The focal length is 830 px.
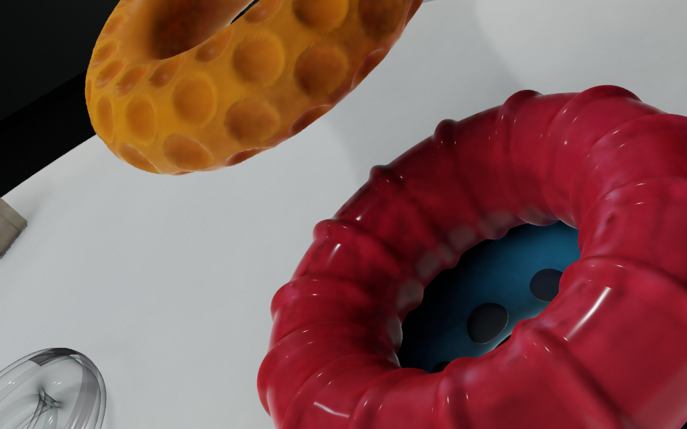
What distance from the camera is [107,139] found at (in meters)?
0.168

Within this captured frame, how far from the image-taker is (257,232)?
1.044ft

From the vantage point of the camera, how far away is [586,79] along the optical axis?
25.9cm

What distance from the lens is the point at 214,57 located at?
14.9 centimetres

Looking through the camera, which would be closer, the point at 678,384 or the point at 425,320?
the point at 678,384

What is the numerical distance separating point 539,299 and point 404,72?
0.577 ft

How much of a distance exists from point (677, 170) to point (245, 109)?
0.072 metres

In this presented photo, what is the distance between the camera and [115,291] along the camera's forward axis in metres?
0.359

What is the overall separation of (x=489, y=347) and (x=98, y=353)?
0.190 metres

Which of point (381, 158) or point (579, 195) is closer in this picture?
point (579, 195)

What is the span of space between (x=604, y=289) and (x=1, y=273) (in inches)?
16.67

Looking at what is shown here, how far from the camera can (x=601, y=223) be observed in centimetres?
13.0

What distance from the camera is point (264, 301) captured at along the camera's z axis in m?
0.280

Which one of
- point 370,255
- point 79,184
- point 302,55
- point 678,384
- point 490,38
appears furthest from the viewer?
point 79,184

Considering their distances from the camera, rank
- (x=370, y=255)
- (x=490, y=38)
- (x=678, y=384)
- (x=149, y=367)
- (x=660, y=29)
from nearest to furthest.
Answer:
(x=678, y=384) < (x=370, y=255) < (x=660, y=29) < (x=149, y=367) < (x=490, y=38)

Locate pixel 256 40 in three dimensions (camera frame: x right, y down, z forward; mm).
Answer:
(-15, -30, 144)

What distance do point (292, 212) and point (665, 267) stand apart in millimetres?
206

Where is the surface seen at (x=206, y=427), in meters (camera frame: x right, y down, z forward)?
(-0.041, 0.064, 0.249)

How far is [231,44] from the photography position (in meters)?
0.145

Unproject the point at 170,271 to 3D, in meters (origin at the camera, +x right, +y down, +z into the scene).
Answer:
(-0.071, 0.023, 0.341)

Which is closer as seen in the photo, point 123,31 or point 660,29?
point 123,31

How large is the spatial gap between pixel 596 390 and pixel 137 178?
36.7cm

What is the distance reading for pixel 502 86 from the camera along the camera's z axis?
0.286 m
